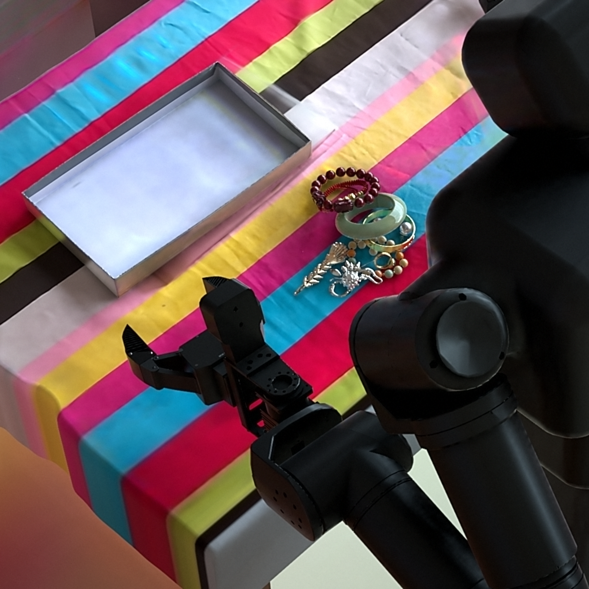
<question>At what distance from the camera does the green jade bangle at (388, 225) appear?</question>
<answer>About 7.7 ft from the camera.</answer>
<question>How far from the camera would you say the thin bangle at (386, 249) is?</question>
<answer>It's about 7.7 ft away.</answer>
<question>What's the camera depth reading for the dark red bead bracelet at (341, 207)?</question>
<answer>Estimated at 7.8 ft.</answer>
